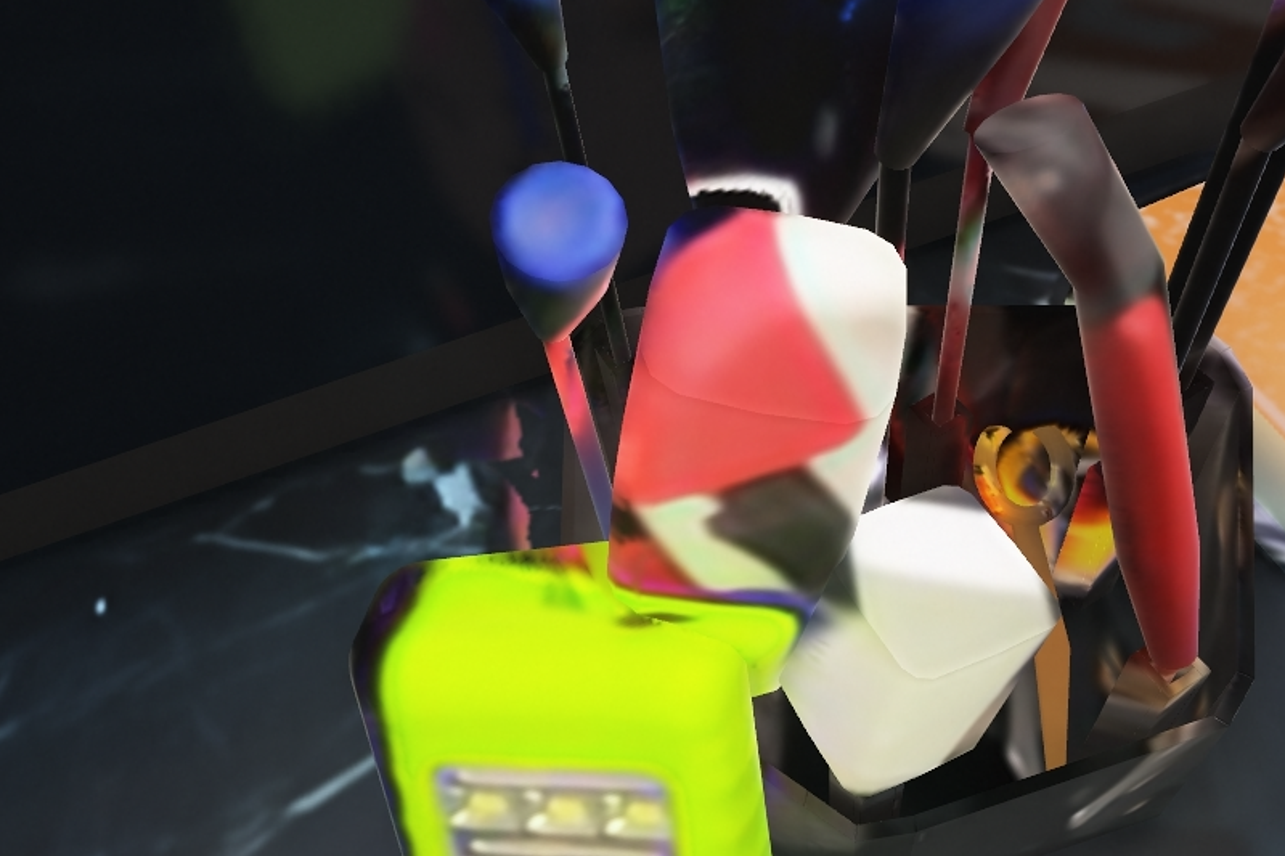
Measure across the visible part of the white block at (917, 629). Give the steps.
Actual size ≈ 4.6 cm
Edges: (828, 764), (992, 518)
Size in pixels = √((992 − 828)² + (764 − 518)²) = 296 px
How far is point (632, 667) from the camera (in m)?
0.178
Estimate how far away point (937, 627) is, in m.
0.154
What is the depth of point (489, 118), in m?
0.264
